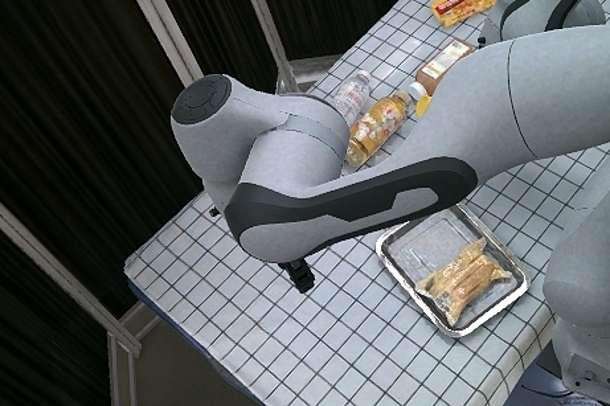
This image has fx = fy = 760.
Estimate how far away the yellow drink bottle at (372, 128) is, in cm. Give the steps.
Physical span ~ 6.7 cm
Endpoints: (361, 117), (384, 140)
Apparent span = sqrt((384 - 361)**2 + (140 - 117)**2) = 33 px
Distance = focal length * physical span / apparent span = 760 * 6.7 / 33 = 154.3 cm
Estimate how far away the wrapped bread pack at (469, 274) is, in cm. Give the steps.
Physical span ~ 12.3 cm
Endpoints: (435, 303), (489, 258)
Apparent span = sqrt((489 - 435)**2 + (303 - 258)**2) = 70 px
Distance = focal length * physical span / apparent span = 760 * 12.3 / 70 = 133.5 cm
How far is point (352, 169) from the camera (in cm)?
153.3
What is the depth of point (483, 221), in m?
1.413
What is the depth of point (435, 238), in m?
1.401
